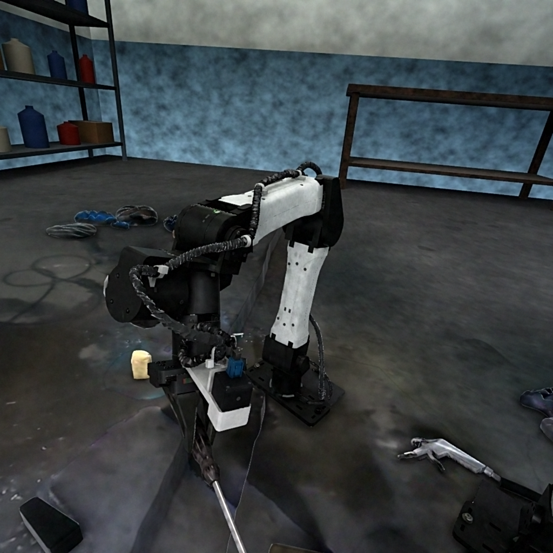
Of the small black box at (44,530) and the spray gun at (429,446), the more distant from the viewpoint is the spray gun.
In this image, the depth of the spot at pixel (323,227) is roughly 55.9cm.
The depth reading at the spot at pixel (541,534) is 39.3cm.
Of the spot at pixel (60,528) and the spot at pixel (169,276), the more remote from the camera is the spot at pixel (60,528).
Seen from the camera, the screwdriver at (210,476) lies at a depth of 35.7cm.
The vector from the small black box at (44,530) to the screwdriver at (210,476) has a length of 27.8cm.
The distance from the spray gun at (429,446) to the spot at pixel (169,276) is 58.0cm.
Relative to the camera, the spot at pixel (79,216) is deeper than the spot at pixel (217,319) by 123.6cm.
